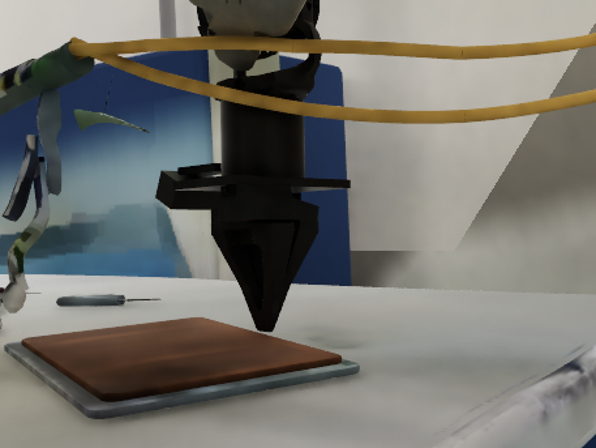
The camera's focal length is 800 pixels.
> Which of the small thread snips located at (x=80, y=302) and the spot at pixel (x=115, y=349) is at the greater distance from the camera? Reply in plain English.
The farther one is the small thread snips located at (x=80, y=302).
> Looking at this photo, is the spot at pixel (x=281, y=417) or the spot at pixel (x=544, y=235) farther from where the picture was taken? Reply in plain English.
The farther one is the spot at pixel (x=544, y=235).
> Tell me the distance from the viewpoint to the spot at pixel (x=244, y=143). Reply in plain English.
The spot at pixel (x=244, y=143) sits about 20.4 inches away.
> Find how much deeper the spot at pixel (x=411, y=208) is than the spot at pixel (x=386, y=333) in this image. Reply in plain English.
About 32.0 inches.
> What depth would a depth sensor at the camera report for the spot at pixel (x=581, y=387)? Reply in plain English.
That's 17.1 inches.
